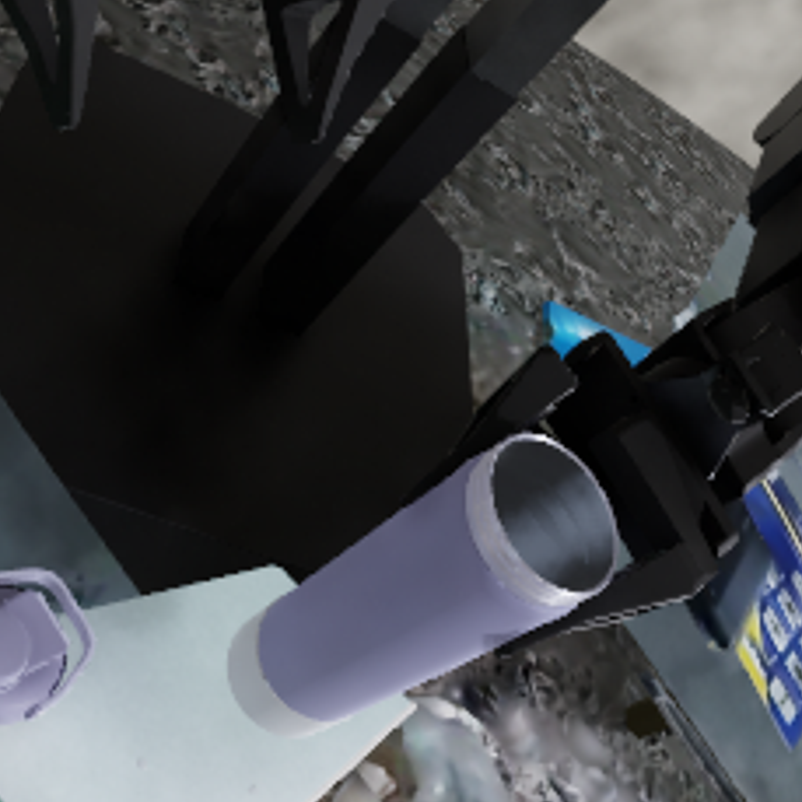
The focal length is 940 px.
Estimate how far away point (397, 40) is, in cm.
65.7
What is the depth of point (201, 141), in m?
1.023
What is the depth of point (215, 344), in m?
0.891
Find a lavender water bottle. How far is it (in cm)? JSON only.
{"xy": [365, 625], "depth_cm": 37.1}
